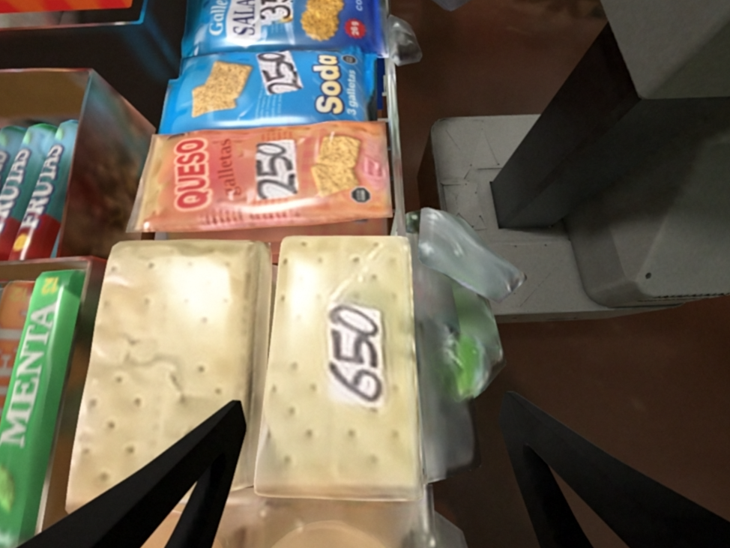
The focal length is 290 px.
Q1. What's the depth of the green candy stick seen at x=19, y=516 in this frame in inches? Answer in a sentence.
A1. The picture puts the green candy stick seen at x=19, y=516 at a depth of 3.6 inches.

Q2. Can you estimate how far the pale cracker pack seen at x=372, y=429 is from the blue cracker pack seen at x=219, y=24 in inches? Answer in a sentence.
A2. Taking depth into account, the blue cracker pack seen at x=219, y=24 and the pale cracker pack seen at x=372, y=429 are 9.2 inches apart.

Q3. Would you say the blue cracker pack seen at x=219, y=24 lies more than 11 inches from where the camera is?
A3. Nope

